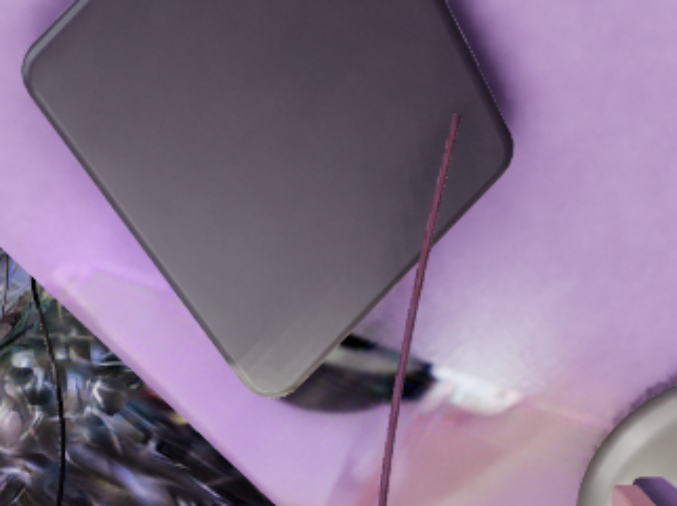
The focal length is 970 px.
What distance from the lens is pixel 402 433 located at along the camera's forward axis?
0.788ft

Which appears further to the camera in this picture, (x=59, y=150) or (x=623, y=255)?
(x=623, y=255)

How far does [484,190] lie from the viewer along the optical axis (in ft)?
0.669

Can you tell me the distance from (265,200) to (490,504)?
0.352ft

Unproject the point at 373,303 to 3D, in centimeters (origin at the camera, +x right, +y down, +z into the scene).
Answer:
(0.8, 1.1, 21.2)

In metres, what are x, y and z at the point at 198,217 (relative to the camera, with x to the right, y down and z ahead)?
(-0.029, -0.007, 0.200)

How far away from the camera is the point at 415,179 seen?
0.201m

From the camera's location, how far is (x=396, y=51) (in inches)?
7.51

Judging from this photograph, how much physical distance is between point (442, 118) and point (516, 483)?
0.344 feet

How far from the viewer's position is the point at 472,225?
0.722 ft

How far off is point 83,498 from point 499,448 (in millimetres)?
1356

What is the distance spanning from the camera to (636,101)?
0.696ft

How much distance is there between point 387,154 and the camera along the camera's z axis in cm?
19.9

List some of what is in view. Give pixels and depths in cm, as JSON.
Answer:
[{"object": "black flat box", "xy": [253, 1], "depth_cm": 18.5}]

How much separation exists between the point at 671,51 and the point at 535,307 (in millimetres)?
65

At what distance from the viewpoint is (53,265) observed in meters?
0.215
